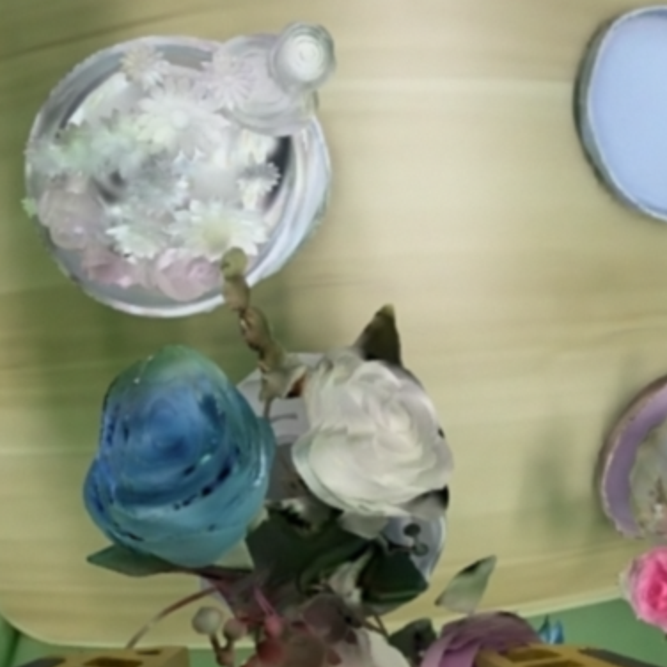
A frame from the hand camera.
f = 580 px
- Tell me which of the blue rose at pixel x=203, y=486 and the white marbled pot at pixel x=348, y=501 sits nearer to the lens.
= blue rose
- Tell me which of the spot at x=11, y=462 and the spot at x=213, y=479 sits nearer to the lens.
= spot at x=213, y=479
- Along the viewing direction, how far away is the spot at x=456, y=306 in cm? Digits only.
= 28.5
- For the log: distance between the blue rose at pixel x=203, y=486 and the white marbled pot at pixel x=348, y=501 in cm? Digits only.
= 4.0
